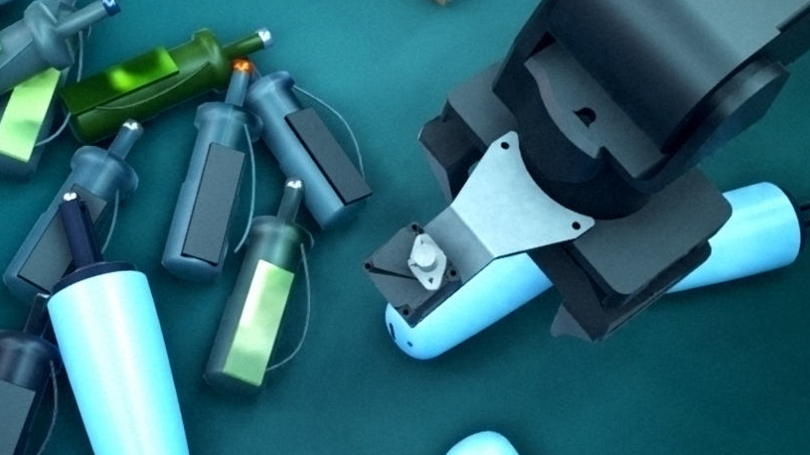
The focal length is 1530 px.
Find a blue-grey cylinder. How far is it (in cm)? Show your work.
Location: (310, 145)
Edges: (265, 75), (359, 212)
Span in the image = √((359 - 265)² + (212 - 75)²) = 166 px
Real span ≈ 7.4 cm
Distance = focal length × real span / span in the image = 1530 × 7.4 / 166 = 68.2 cm
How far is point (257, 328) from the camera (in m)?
0.620
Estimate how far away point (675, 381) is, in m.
0.682
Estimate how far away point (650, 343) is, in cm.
69.0
